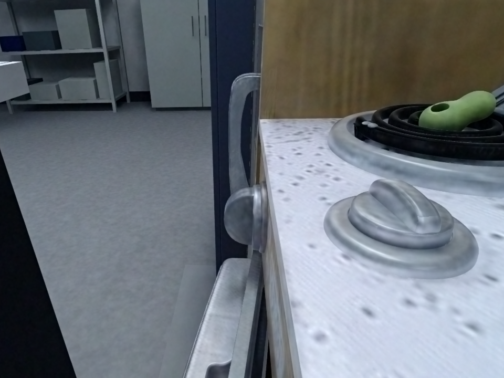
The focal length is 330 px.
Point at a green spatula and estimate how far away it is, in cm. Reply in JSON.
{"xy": [456, 113], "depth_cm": 19.0}
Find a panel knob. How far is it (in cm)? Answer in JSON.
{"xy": [245, 229], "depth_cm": 25.6}
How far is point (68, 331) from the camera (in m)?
0.852
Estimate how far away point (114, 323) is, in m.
0.868
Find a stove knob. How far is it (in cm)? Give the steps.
Pixel: (395, 220)
Endpoints: (391, 245), (414, 187)
Apparent span = sqrt((414 - 391)**2 + (245 - 187)**2) = 62 px
Actual span ~ 2.4 cm
Distance from the camera = focal length * actual span / apparent span = 330 * 2.4 / 62 = 12.8 cm
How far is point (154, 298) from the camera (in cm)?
94.2
